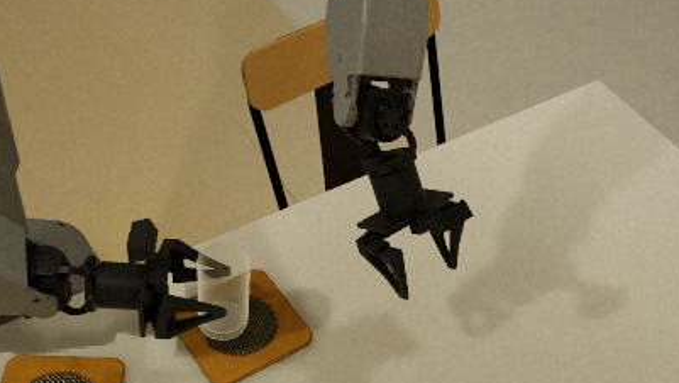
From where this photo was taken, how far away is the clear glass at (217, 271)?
1.33 m
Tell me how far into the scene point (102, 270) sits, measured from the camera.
1.28 m
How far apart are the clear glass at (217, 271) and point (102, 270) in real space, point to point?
0.14 m
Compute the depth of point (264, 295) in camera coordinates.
1.41 m
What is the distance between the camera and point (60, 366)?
1.32 m
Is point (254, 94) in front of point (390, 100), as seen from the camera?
no
